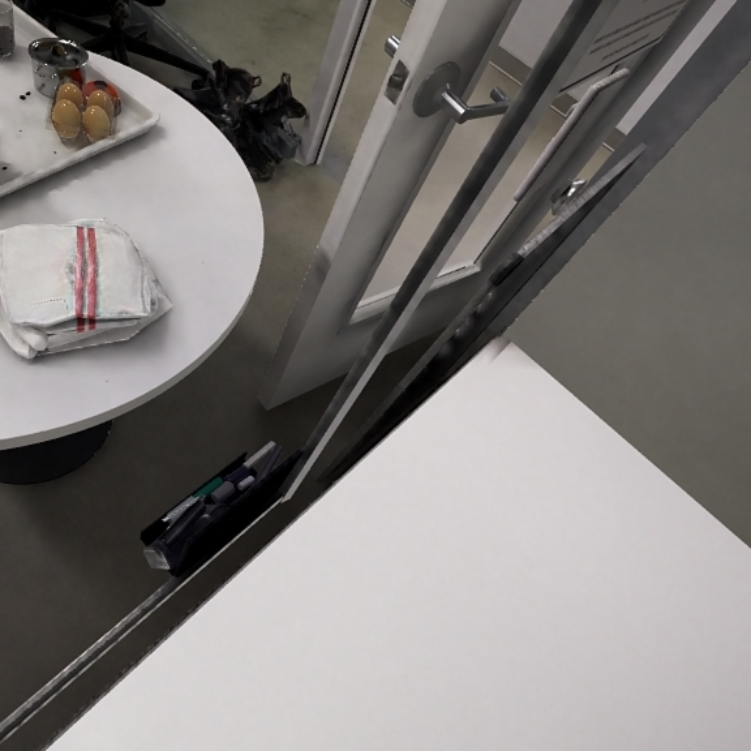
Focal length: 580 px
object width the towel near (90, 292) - 183 millimetres.
